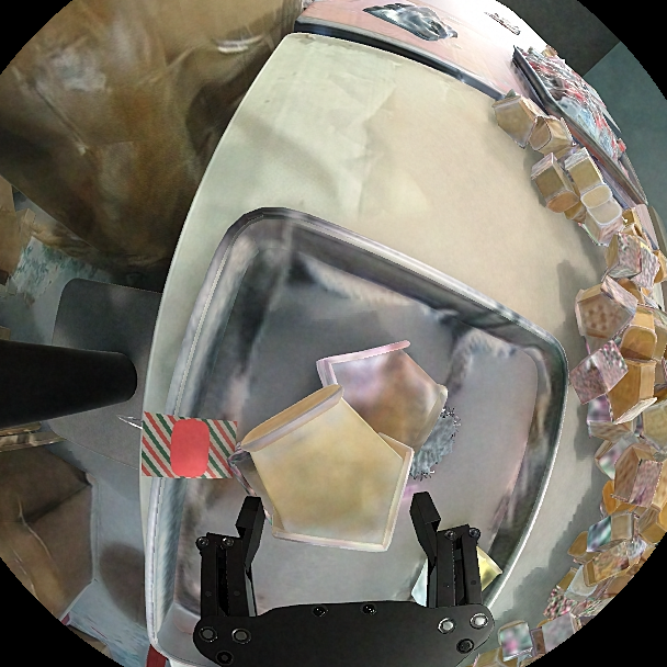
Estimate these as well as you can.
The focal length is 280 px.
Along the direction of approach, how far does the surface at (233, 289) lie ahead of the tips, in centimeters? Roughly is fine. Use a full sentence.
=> Measured along the approach axis, the fingertips are short of the surface at (233, 289) by 10 centimeters.
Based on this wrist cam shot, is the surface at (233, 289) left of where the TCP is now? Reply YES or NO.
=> YES
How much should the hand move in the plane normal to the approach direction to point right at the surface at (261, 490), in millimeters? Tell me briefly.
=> Move the gripper 42 millimeters left and 14 millimeters down.
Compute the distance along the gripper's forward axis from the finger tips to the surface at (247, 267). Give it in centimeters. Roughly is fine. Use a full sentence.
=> In the gripper's forward direction, the gap from the tips to the surface at (247, 267) measures 11 centimeters.
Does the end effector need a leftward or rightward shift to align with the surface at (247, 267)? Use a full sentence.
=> Horizontally, the surface at (247, 267) is offset from the gripper to the left.
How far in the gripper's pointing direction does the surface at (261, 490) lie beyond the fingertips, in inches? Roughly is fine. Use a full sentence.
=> The axial distance from the jaws to the surface at (261, 490) is 1 inch.
